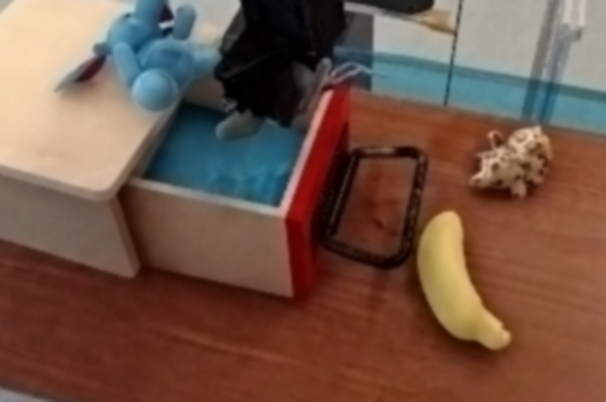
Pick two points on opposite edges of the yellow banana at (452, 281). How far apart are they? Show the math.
Real size ≈ 8.1 cm
Endpoints: (428, 224), (478, 341)
Size in the image = √((478 − 428)² + (341 − 224)²) = 127 px
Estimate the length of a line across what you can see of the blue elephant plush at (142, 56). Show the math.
Real size ≈ 5.8 cm
Endpoints: (109, 30), (182, 88)
Size in the image = √((182 − 109)² + (88 − 30)²) = 93 px
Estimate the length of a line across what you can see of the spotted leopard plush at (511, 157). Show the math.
Real size ≈ 4.7 cm
Endpoints: (484, 151), (549, 167)
Size in the image = √((549 − 484)² + (167 − 151)²) = 67 px
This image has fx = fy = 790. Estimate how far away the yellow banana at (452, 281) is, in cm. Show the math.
Depth = focal length × real size / size in the image = 790 × 8.1 / 127 = 50.4 cm
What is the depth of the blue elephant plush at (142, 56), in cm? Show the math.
Depth = focal length × real size / size in the image = 790 × 5.8 / 93 = 49.3 cm
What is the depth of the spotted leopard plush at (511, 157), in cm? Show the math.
Depth = focal length × real size / size in the image = 790 × 4.7 / 67 = 55.4 cm
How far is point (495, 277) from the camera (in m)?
0.520
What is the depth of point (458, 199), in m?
0.564
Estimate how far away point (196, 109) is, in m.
0.561
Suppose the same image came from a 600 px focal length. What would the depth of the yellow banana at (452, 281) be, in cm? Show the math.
Depth = focal length × real size / size in the image = 600 × 8.1 / 127 = 38.3 cm
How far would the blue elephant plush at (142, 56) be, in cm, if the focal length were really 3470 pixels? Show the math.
Depth = focal length × real size / size in the image = 3470 × 5.8 / 93 = 216.4 cm
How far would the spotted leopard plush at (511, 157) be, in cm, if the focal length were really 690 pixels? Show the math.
Depth = focal length × real size / size in the image = 690 × 4.7 / 67 = 48.4 cm
